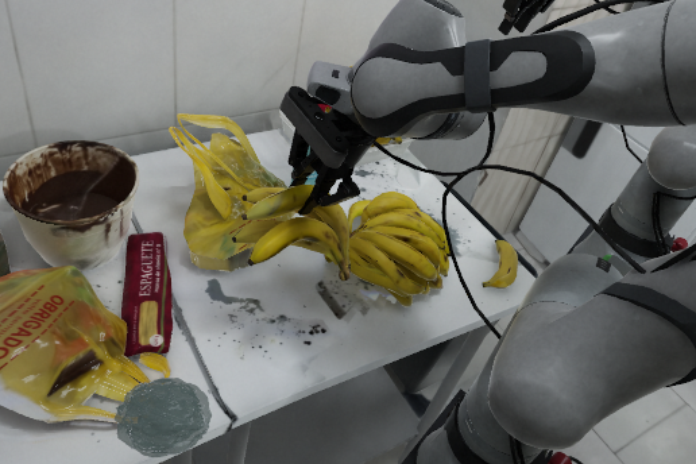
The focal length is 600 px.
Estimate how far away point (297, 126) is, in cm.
76.9
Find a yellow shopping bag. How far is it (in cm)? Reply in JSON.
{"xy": [27, 337], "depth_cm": 83.0}
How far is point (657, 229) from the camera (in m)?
1.118
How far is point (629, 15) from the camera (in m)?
0.518
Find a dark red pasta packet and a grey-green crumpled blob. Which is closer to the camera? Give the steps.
Dark red pasta packet: pixel (147, 286), depth ~ 103.3 cm
Grey-green crumpled blob: pixel (180, 424), depth ~ 83.2 cm
Depths: 83.2 < 103.3
Closer to the camera: grey-green crumpled blob
